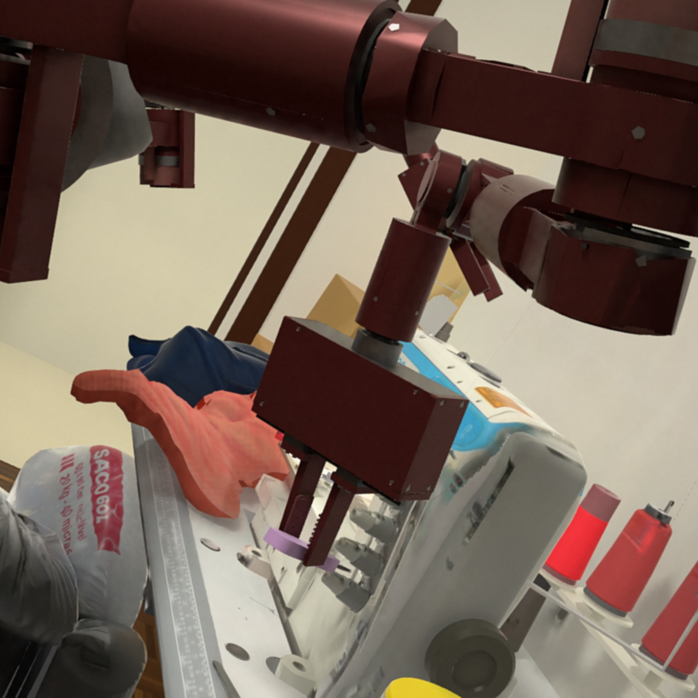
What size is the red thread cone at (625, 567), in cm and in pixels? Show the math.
Physical size ≈ 12.6 cm
Opposite edges: (602, 607), (661, 509)
Size in pixels = √((661 − 602)² + (607 − 509)²) = 114 px
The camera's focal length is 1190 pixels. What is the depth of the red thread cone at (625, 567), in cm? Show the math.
Depth = focal length × physical size / size in pixels = 1190 × 12.6 / 114 = 131.5 cm
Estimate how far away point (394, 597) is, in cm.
105.5
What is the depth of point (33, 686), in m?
1.82
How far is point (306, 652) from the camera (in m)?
1.14
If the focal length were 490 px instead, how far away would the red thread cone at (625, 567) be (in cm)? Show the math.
Depth = focal length × physical size / size in pixels = 490 × 12.6 / 114 = 54.2 cm
